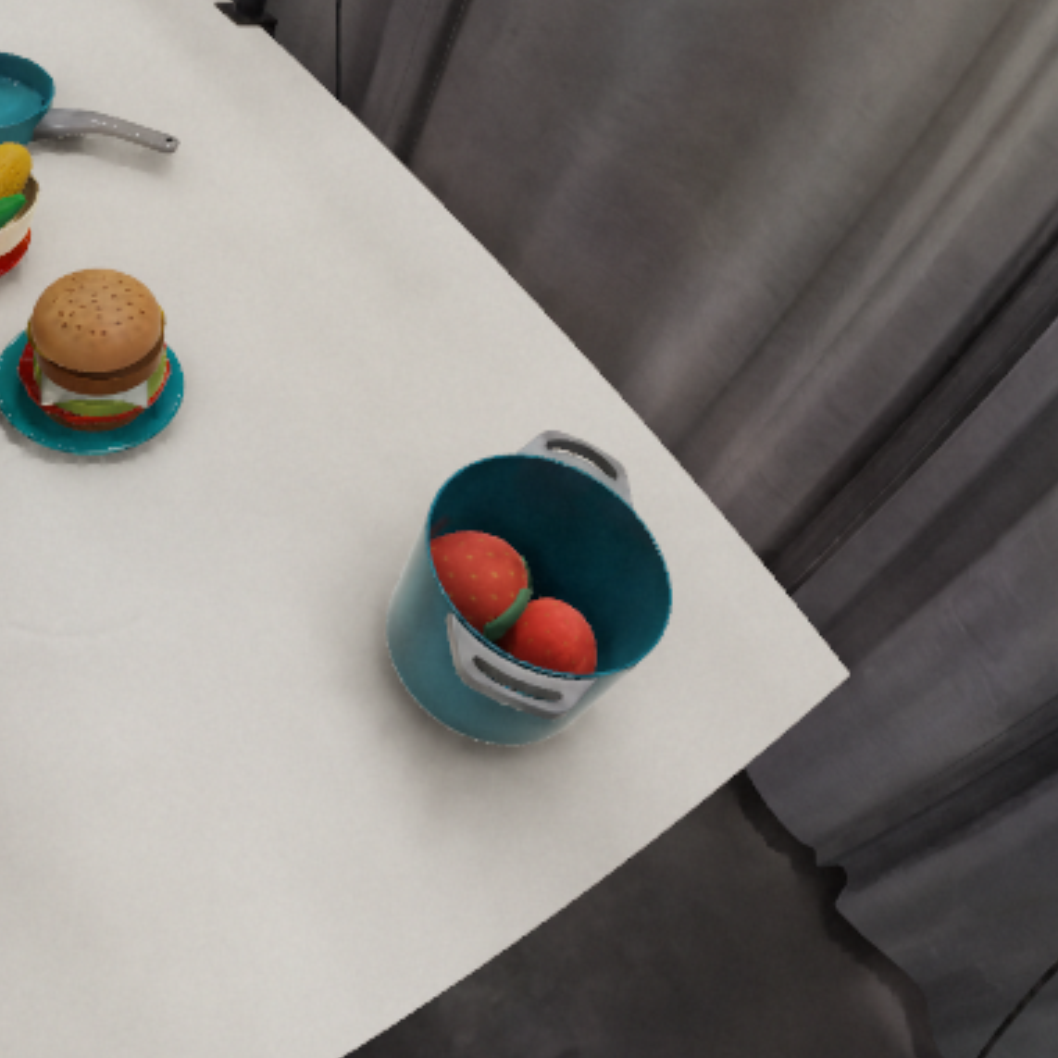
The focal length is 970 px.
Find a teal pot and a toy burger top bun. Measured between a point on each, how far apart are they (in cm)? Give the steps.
Teal pot: at (620, 592), depth ≈ 45.1 cm
Toy burger top bun: at (98, 315), depth ≈ 43.2 cm
Gap across the image ≈ 27.9 cm
Depth gap = 45.1 − 43.2 = 1.9 cm
Straight-line distance = √(gap across the image² + depth gap²) = √(27.9² + 1.9²) = 28.0 cm
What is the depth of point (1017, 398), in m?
0.82
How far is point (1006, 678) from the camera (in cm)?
92.8
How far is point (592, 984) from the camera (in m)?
1.14
